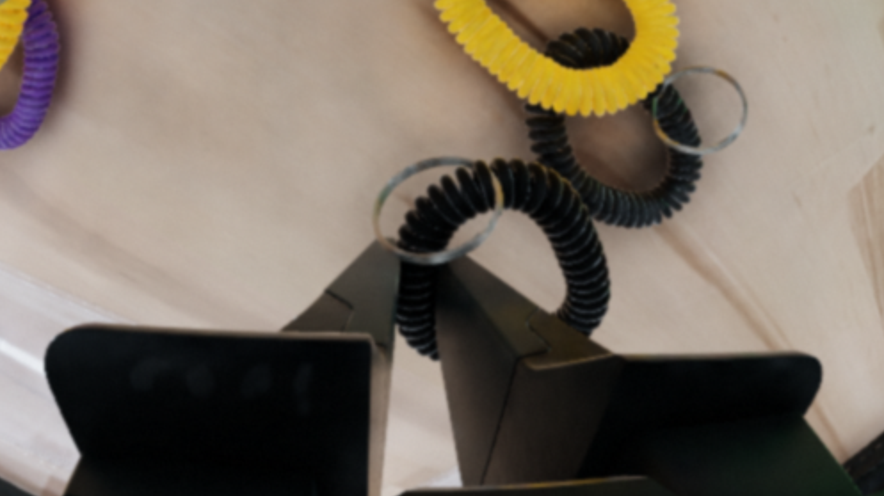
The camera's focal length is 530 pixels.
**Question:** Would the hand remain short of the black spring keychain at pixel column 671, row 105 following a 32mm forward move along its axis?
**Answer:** nope

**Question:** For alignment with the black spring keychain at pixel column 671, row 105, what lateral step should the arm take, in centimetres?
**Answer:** For the black spring keychain at pixel column 671, row 105: 6.5cm to the right.

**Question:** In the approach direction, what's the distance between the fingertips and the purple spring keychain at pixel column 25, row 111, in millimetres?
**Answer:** 17mm from the fingertips.

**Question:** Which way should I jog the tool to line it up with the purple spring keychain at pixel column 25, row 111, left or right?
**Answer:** Easy: left.

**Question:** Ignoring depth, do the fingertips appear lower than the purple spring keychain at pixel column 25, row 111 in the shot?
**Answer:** Yep.

